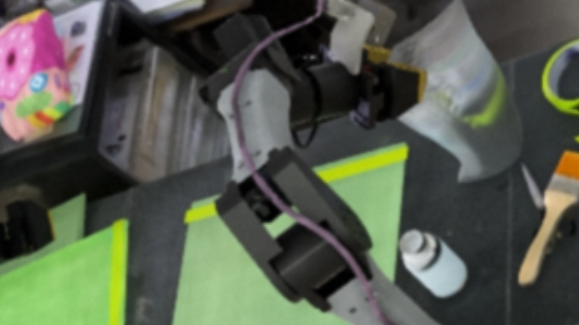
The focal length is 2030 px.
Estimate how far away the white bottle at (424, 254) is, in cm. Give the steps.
Physical size ≈ 9.4 cm
Edges: (403, 233), (460, 290)
Apparent size = √((460 - 403)² + (290 - 233)²) = 81 px
Distance = focal length × physical size / apparent size = 2030 × 9.4 / 81 = 235.6 cm
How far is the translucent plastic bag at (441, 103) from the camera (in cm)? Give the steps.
Physical size ≈ 12.8 cm
Edges: (406, 123), (501, 71)
Apparent size = √((501 - 406)² + (123 - 71)²) = 108 px
Distance = focal length × physical size / apparent size = 2030 × 12.8 / 108 = 240.6 cm
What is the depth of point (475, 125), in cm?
228.9
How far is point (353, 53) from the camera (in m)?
2.17
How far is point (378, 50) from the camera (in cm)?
225.6
